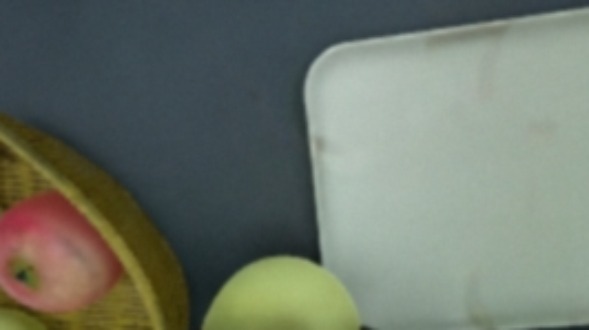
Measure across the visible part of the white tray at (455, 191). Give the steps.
Actual size ≈ 22.6 cm
Edge pixels: (550, 13), (582, 325)
Apparent size = √((582 − 550)² + (325 − 13)²) = 314 px
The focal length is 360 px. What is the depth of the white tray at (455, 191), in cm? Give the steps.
Distance from the camera = focal length × actual size / apparent size = 360 × 22.6 / 314 = 25.9 cm
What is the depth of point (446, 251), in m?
0.281
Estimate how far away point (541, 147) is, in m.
0.260
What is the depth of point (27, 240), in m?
0.217
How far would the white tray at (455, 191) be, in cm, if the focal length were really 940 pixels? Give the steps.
Distance from the camera = focal length × actual size / apparent size = 940 × 22.6 / 314 = 67.7 cm
